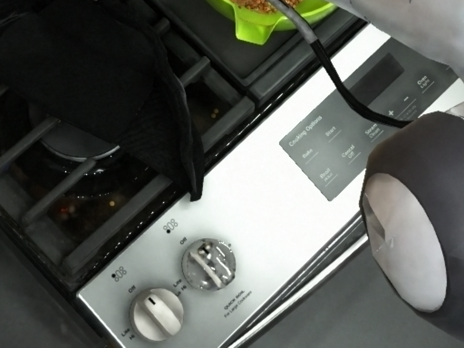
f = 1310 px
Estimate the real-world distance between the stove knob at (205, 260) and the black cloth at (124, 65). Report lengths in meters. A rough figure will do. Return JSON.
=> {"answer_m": 0.2}
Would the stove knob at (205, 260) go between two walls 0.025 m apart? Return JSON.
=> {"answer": false}
